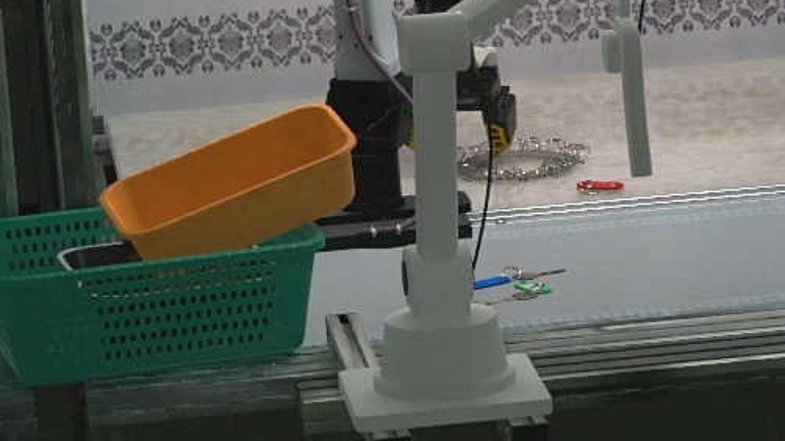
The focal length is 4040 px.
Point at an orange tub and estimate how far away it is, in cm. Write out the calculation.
Pixel: (189, 211)
Endpoints: (125, 237), (356, 143)
Span in the image = √((356 − 125)² + (237 − 143)²) = 249 px
Actual span ≈ 22.7 cm
Depth = focal length × actual span ÷ span in the image = 4040 × 22.7 ÷ 249 = 368.3 cm
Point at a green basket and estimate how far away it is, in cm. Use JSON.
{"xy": [38, 343], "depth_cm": 361.1}
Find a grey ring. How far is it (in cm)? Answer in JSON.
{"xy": [557, 158], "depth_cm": 440.3}
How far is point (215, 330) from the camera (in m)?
3.66
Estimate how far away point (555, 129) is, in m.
4.63
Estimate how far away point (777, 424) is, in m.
6.20
